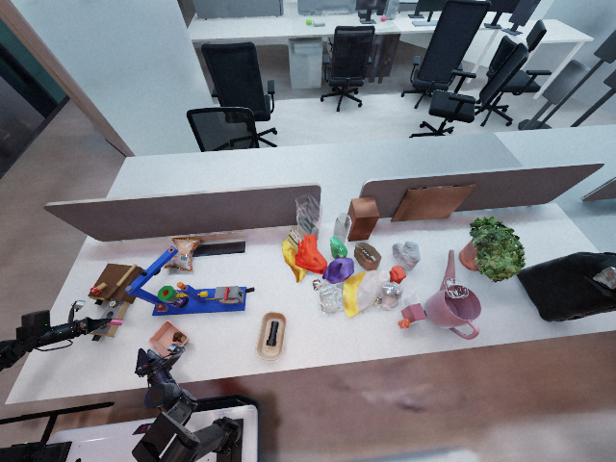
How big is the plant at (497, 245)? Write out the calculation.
Actual size ~ 25.0 cm
Edges: (482, 274), (507, 226)
Size in the image = sqrt((507 - 482)**2 + (274 - 226)**2) = 54 px
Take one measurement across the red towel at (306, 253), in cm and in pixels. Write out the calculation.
Actual size ~ 17.3 cm
Edges: (302, 241), (315, 273)
Size in the image = sqrt((315 - 302)**2 + (273 - 241)**2) = 35 px
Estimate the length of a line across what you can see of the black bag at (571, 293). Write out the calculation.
Actual size ~ 27.8 cm
Edges: (564, 256), (577, 318)
Size in the image = sqrt((577 - 564)**2 + (318 - 256)**2) = 63 px
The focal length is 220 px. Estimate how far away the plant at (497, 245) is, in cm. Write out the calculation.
Depth = focal length * actual size / size in the image = 220 * 25.0 / 54 = 101.9 cm
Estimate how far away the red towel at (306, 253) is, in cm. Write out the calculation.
Depth = focal length * actual size / size in the image = 220 * 17.3 / 35 = 108.7 cm
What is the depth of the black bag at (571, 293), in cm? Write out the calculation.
Depth = focal length * actual size / size in the image = 220 * 27.8 / 63 = 97.1 cm
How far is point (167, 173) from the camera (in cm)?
151.1
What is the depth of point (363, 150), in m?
1.637
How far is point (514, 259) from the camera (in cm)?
92.9
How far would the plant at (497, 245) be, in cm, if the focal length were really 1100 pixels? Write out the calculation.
Depth = focal length * actual size / size in the image = 1100 * 25.0 / 54 = 509.3 cm
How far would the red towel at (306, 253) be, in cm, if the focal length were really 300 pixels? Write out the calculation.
Depth = focal length * actual size / size in the image = 300 * 17.3 / 35 = 148.3 cm
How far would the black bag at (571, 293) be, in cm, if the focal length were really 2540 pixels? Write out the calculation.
Depth = focal length * actual size / size in the image = 2540 * 27.8 / 63 = 1120.8 cm
